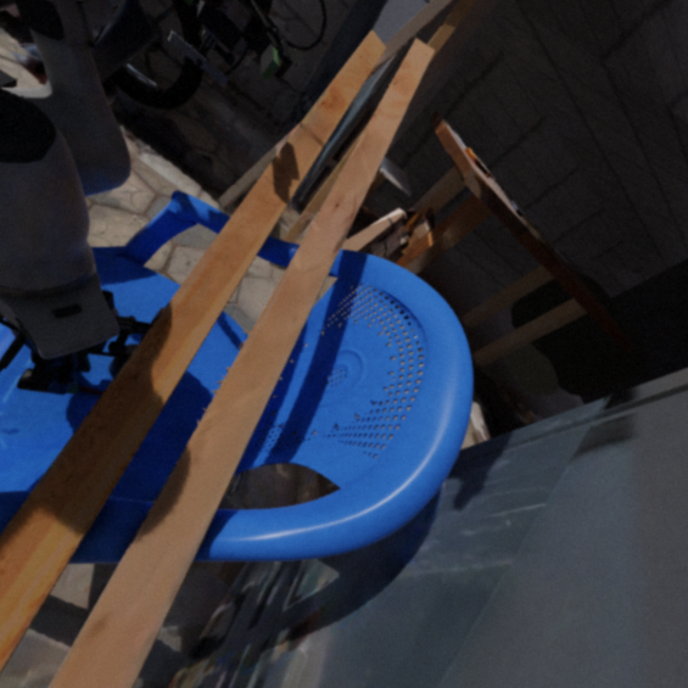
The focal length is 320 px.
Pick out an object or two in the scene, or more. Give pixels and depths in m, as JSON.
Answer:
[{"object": "narrow wooden plank", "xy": [1, 574], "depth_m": 0.234}, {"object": "long weathered timber", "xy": [425, 17], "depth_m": 1.246}, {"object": "blue plastic chair", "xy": [409, 459], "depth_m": 0.385}]

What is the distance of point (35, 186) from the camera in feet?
0.739

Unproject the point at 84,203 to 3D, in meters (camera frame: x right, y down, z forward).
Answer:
(-0.225, -0.122, 0.274)

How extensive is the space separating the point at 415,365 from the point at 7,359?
1.490 ft

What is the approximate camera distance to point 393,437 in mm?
418

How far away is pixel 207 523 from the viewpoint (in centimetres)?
31.0

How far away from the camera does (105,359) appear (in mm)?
527

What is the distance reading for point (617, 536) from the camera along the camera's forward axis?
320 millimetres

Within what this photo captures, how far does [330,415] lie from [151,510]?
26.9cm

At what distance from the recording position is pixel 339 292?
24.90 inches

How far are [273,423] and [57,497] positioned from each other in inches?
13.80

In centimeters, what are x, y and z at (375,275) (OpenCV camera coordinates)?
(6.0, -13.0, 60.2)

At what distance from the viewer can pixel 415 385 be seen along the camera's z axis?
46.1 centimetres

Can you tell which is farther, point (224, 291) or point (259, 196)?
point (259, 196)

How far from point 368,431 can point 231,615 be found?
2.011 ft

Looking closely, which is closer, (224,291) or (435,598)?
(224,291)

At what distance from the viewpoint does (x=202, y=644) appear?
2.365 feet
